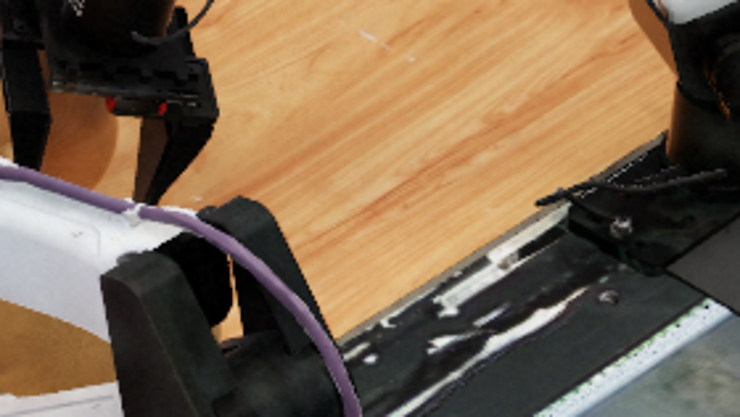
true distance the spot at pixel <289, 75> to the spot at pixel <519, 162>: 0.5 ft.
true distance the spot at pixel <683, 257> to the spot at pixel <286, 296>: 2.2 ft.
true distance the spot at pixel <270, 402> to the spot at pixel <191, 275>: 0.2 ft.
